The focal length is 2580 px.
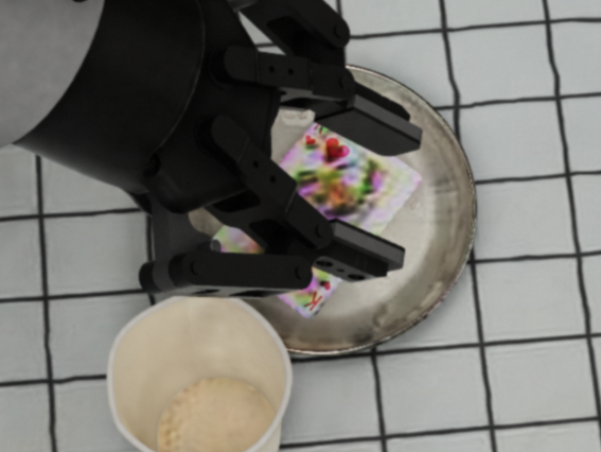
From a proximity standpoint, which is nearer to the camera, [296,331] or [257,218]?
[257,218]

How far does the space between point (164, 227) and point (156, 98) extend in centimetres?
5.4

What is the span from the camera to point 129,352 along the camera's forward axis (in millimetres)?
1055

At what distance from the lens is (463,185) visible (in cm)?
114.5

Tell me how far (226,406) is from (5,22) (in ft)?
1.113

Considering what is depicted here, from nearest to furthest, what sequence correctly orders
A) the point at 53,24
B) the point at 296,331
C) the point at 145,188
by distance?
the point at 53,24 → the point at 145,188 → the point at 296,331

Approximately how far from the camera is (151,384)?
3.572ft

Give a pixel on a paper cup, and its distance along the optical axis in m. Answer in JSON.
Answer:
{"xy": [177, 385], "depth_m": 1.111}

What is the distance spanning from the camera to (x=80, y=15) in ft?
2.705

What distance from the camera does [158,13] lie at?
0.855 meters

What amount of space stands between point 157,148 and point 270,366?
22.7 cm

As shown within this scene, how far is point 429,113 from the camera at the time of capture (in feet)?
3.788

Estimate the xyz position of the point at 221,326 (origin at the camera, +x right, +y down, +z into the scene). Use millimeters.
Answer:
(-33, 42, 1073)

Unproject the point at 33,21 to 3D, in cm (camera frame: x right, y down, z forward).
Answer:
(-8.5, -6.5, 81.5)

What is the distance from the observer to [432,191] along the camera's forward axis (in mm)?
1152

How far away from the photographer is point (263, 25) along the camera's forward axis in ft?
3.107

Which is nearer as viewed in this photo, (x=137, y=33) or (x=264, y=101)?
(x=137, y=33)

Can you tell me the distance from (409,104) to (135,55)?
0.330m
